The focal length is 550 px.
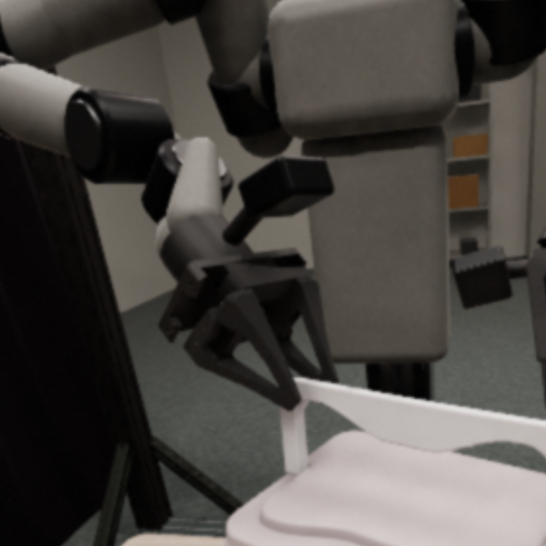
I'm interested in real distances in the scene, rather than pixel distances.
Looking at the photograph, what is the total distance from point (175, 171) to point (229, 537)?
0.260 metres

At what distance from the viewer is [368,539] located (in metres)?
0.288

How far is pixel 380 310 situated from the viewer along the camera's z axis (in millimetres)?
688

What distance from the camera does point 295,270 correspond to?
0.401m

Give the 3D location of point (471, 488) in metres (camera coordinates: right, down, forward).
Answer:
(0.128, 0.139, 0.317)

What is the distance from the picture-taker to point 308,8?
0.632m

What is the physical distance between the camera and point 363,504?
32.1 cm

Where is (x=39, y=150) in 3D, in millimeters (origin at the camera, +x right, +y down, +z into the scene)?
(-513, -248, 1429)

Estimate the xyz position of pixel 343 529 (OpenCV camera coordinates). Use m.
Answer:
(0.042, 0.154, 0.300)

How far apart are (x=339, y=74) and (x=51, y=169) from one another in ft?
3.234

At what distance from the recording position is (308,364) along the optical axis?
1.288ft

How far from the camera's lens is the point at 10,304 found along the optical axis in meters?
1.726

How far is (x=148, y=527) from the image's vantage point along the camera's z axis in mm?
1585

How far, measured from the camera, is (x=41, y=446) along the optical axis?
1.670 meters
